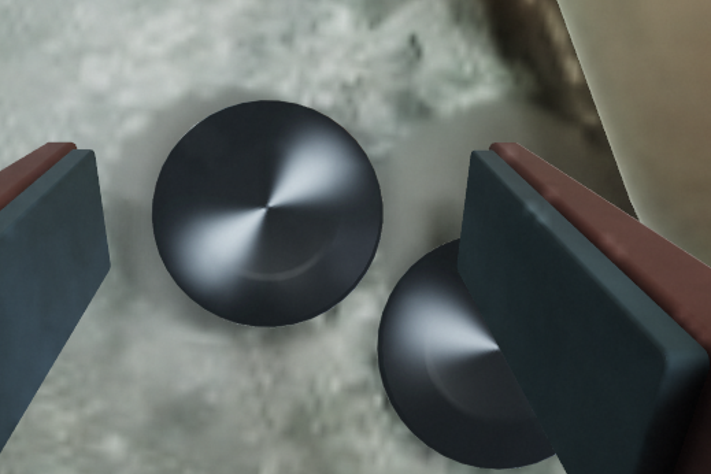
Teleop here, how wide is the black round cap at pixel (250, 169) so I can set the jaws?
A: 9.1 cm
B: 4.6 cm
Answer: B
